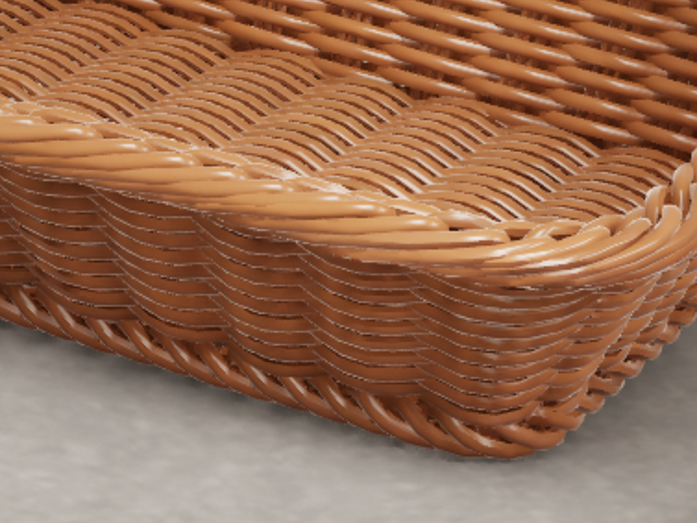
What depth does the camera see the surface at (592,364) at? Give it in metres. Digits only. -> 0.731
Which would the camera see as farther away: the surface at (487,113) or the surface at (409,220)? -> surface at (487,113)
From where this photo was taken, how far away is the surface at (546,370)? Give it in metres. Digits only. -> 0.720
